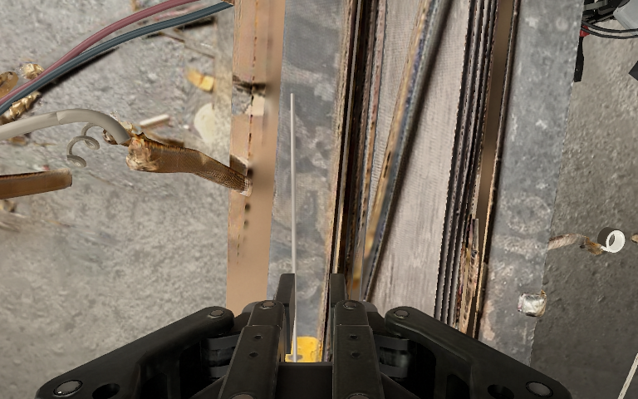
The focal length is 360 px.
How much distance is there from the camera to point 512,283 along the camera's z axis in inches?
9.33

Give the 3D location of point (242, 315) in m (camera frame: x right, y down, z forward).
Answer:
(-0.029, 0.045, 0.139)

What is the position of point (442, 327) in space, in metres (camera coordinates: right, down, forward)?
(0.040, 0.042, 0.118)

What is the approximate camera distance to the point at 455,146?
0.728 feet

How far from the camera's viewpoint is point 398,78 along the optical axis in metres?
0.213

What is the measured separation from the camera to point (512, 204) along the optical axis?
23.0 centimetres

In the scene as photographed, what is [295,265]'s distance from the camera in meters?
0.233

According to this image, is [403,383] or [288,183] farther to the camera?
[288,183]

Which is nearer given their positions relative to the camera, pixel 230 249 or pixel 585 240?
pixel 230 249

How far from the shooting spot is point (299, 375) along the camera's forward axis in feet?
0.319

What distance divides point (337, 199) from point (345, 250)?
0.115 ft

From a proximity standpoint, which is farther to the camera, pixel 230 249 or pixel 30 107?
pixel 30 107

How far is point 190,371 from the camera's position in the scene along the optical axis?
126 millimetres

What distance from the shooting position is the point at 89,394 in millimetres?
86

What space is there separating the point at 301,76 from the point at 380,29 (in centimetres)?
5.4

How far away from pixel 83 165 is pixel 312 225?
0.167m

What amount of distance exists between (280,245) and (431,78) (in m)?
0.138

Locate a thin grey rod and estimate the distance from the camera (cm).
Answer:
[292, 222], 22.9 cm
